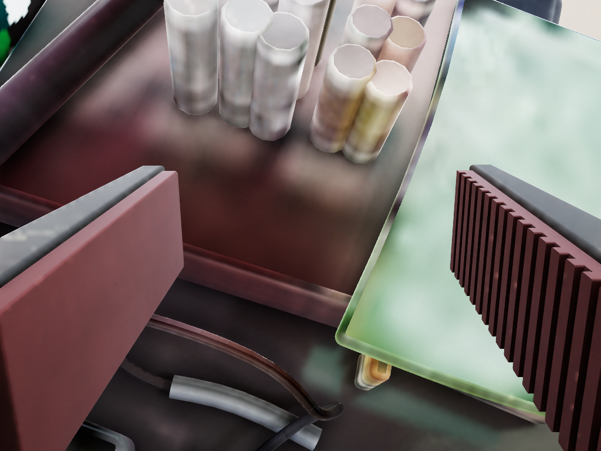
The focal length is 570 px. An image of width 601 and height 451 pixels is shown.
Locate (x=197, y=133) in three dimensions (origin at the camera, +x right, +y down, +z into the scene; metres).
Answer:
(-0.037, -0.033, 0.203)

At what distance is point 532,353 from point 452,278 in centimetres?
11.2

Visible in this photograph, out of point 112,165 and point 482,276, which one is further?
point 112,165

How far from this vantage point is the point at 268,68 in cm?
17.0

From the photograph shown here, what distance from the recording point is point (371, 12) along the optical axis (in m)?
0.181

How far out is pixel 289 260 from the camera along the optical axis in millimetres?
189

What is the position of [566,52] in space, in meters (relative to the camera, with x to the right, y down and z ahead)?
(0.108, -0.071, 0.234)

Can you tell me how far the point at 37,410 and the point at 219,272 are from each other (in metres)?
0.137

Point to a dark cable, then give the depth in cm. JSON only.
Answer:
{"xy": [237, 398], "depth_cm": 19.6}

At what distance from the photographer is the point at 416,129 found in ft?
0.712

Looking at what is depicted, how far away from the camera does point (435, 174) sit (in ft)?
0.651

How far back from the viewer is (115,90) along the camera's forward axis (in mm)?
206

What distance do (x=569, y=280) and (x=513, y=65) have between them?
18.4 cm

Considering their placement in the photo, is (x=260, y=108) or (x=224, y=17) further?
(x=260, y=108)

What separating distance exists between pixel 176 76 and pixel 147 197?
0.102 metres

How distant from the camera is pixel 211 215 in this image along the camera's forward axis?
0.628 feet

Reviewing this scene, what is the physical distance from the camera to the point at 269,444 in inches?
7.29
